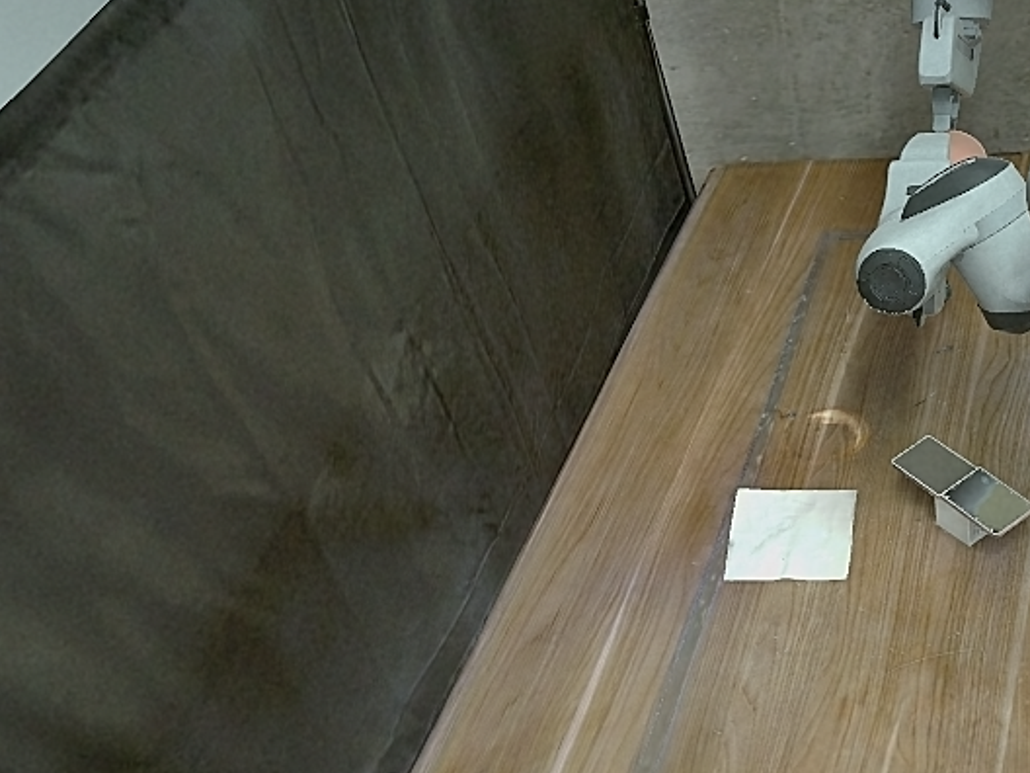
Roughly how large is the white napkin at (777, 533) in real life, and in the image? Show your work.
True size ~ 15.0 cm
Endpoints: (729, 533), (852, 535)
Size in pixels = sqrt((852 - 729)**2 + (535 - 533)**2) = 123 px
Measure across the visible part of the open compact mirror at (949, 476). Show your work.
True size ~ 16.1 cm
Endpoints: (909, 448), (1016, 523)
Size in pixels = sqrt((1016 - 909)**2 + (523 - 448)**2) = 131 px
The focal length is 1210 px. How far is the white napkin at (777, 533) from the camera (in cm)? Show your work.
Distance from the camera = focal length * true size / size in pixels = 1210 * 15.0 / 123 = 147.6 cm
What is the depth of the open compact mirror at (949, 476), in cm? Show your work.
Distance from the camera = focal length * true size / size in pixels = 1210 * 16.1 / 131 = 148.7 cm
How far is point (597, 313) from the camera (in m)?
1.83
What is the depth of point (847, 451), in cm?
158.6
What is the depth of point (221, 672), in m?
1.06
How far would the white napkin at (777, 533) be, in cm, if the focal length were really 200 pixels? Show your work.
Distance from the camera = focal length * true size / size in pixels = 200 * 15.0 / 123 = 24.4 cm
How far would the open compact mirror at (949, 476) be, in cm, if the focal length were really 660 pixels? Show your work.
Distance from the camera = focal length * true size / size in pixels = 660 * 16.1 / 131 = 81.1 cm
